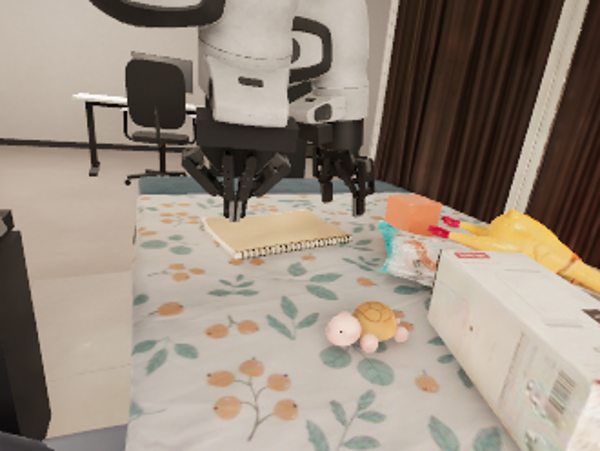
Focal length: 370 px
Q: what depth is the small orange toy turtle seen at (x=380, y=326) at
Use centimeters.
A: 35
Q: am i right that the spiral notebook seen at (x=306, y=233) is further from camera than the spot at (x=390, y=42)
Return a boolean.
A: False
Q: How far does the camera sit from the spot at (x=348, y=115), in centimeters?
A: 56
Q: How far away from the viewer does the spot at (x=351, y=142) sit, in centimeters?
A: 58
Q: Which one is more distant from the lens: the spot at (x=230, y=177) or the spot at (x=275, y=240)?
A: spot at (x=275, y=240)
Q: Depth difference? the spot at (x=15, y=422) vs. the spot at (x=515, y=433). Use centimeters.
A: 27
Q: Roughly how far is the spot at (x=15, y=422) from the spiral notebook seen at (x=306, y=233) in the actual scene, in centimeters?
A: 45
